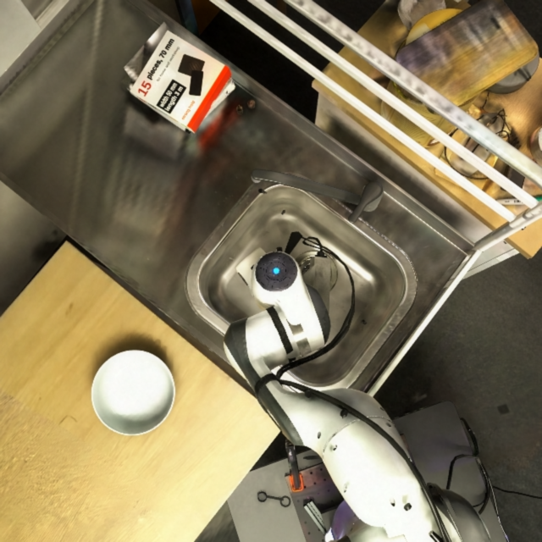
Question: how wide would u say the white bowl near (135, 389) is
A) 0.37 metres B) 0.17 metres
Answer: B

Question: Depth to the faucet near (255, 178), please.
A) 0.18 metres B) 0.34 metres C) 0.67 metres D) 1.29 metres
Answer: D

